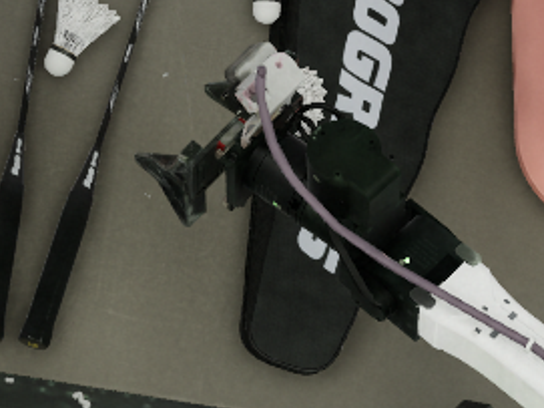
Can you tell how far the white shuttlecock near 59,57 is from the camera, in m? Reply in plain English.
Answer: The picture puts the white shuttlecock near 59,57 at a depth of 1.78 m.
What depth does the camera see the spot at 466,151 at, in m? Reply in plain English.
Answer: From the viewpoint of this photo, the spot at 466,151 is 1.86 m away.
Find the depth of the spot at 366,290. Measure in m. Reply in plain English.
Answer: From the lens, the spot at 366,290 is about 1.43 m away.
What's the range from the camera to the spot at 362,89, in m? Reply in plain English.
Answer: From the viewpoint of this photo, the spot at 362,89 is 1.82 m away.
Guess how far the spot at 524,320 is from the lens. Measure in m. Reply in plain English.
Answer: The z-distance from the camera to the spot at 524,320 is 1.40 m.
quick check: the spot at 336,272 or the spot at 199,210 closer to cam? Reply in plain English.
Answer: In the comparison between the spot at 336,272 and the spot at 199,210, the closer to the camera is the spot at 199,210.
